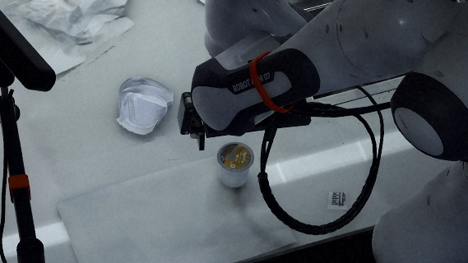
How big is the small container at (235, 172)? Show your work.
Real size: about 6.1 cm
Edges: (235, 142), (235, 187)
Size in the image = 187 - 142 = 45 px
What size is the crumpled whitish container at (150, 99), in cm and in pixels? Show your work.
Real size: about 7.4 cm
Edges: (118, 89), (162, 118)
Size in the image = sqrt((162 - 118)^2 + (118 - 89)^2) = 53 px
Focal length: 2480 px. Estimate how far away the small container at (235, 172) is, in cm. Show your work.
Distance = focal length * real size / size in the image = 2480 * 6.1 / 45 = 336.2 cm
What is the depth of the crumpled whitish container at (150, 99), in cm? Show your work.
Distance = focal length * real size / size in the image = 2480 * 7.4 / 53 = 346.3 cm
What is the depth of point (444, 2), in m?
2.711
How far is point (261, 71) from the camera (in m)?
2.870
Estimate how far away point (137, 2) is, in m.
3.531
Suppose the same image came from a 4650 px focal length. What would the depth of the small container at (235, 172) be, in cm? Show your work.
Distance = focal length * real size / size in the image = 4650 * 6.1 / 45 = 630.3 cm
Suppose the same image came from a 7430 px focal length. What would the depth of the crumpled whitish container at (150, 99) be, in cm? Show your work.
Distance = focal length * real size / size in the image = 7430 * 7.4 / 53 = 1037.4 cm
